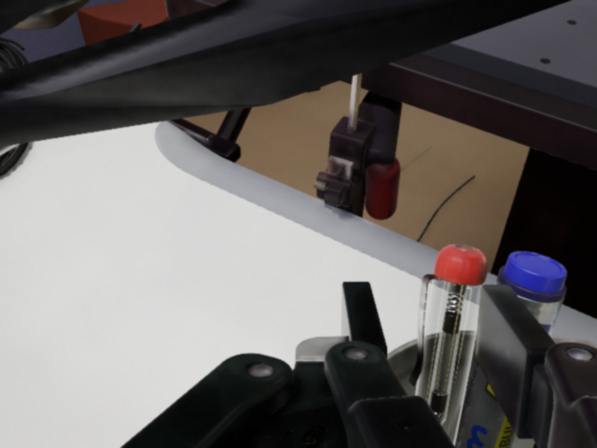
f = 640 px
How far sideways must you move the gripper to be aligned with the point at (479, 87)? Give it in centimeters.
right: 6.1
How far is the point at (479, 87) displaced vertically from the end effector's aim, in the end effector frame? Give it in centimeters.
up: 4.2
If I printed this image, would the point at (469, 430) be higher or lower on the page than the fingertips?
Lower
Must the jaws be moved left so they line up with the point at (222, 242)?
Yes
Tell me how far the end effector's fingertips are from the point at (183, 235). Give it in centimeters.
22.6
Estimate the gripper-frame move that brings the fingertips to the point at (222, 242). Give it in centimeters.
left: 8.2, down: 4.4, forward: 19.2
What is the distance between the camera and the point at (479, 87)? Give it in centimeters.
35.1
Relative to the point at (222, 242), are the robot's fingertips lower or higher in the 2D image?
Lower
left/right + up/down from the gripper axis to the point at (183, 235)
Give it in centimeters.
left: 10.5, down: 4.1
